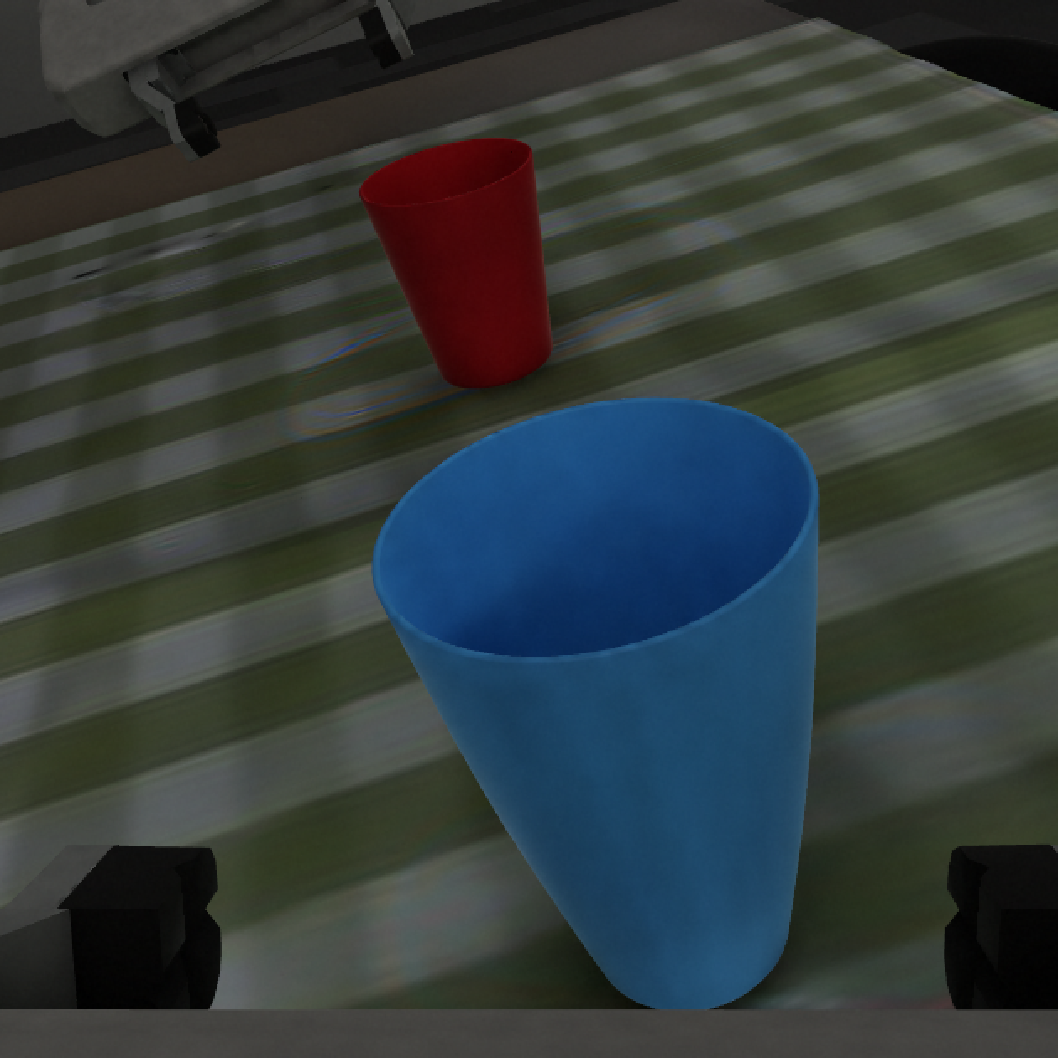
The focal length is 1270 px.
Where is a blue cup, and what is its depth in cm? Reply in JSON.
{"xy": [659, 623], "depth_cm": 26.5}
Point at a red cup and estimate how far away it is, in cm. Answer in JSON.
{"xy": [474, 304], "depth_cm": 47.6}
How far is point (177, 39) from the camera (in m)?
0.55
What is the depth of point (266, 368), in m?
0.56
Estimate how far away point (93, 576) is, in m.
0.45
